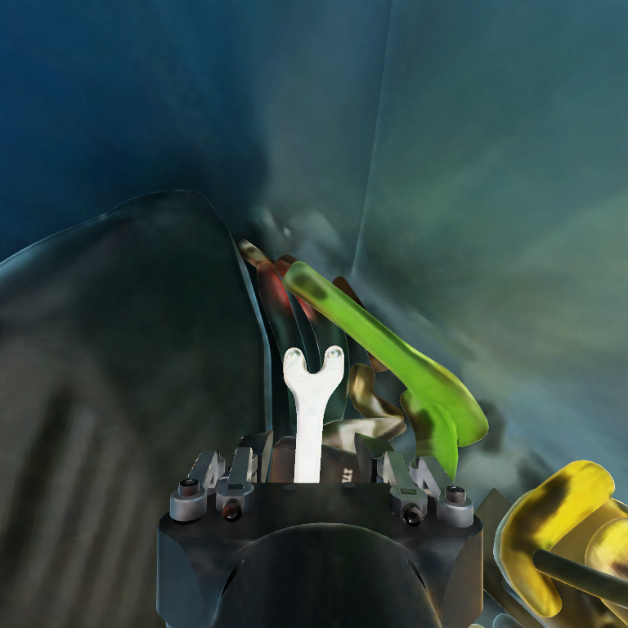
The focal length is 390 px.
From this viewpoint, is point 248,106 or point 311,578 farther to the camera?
point 248,106

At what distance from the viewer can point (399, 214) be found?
215mm

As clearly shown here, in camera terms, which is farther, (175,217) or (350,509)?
(175,217)

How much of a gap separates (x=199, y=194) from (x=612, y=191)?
23.2 centimetres

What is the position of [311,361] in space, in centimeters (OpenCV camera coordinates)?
(-0.2, 4.1, 33.7)

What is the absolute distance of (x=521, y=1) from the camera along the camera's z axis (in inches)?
4.01

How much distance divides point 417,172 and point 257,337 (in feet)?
0.566

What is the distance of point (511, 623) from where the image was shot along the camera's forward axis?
22.3cm

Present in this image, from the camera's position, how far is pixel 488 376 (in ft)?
0.939

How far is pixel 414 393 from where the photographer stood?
307 mm

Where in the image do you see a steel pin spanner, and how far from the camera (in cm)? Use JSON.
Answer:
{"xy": [322, 387], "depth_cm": 28.5}

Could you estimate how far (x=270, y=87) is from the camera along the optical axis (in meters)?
0.216

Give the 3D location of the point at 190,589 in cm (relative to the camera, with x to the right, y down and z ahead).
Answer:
(-3.1, 6.9, 9.7)

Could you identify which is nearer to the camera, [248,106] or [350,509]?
[350,509]

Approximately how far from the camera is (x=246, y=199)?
1.113ft

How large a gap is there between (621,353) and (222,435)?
0.221 metres

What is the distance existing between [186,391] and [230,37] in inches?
7.56

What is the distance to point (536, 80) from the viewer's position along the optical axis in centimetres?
11.4
